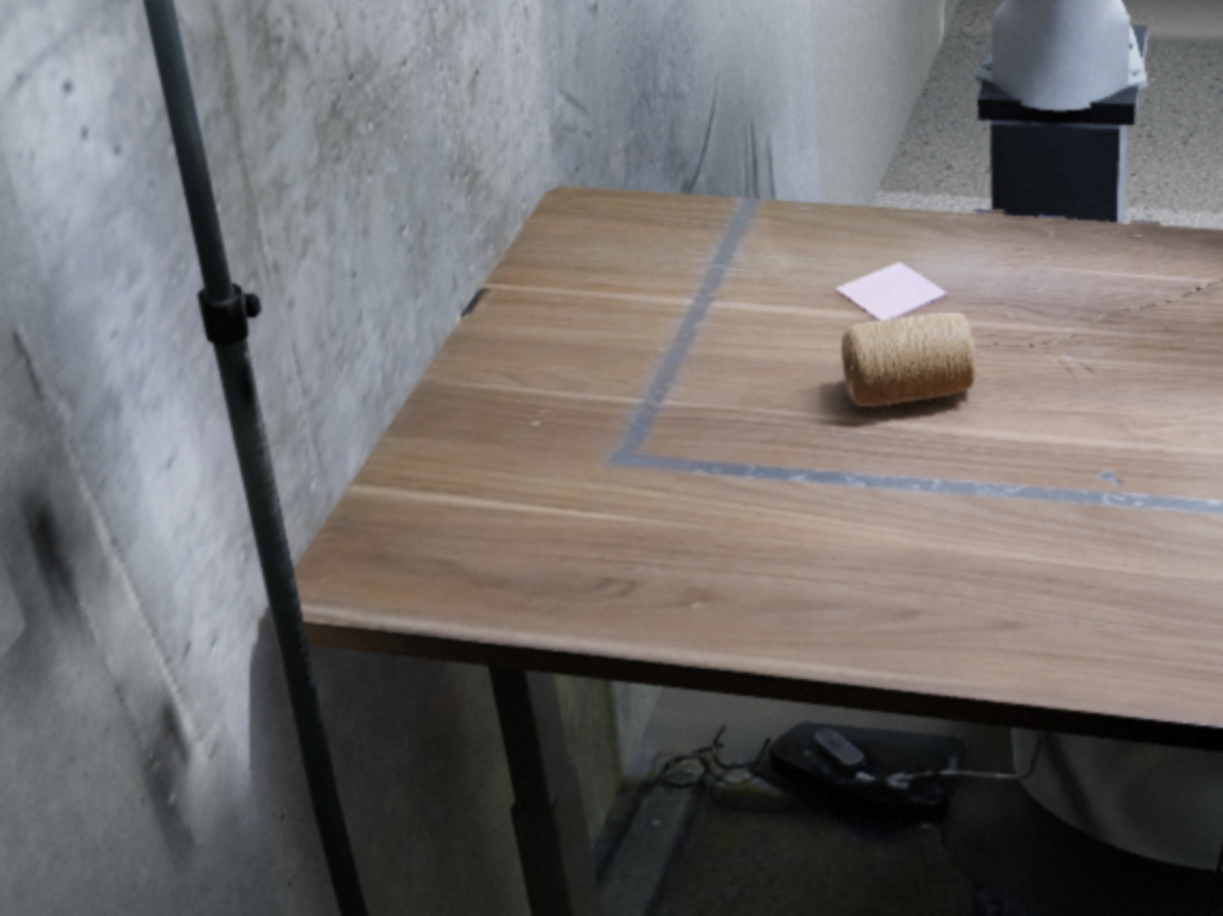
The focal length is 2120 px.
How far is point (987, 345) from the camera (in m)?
1.951
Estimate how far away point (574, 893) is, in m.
2.261
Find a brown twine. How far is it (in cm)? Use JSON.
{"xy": [921, 362], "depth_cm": 183.9}
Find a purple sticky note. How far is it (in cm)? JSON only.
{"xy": [885, 288], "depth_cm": 203.4}
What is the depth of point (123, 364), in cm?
146.6
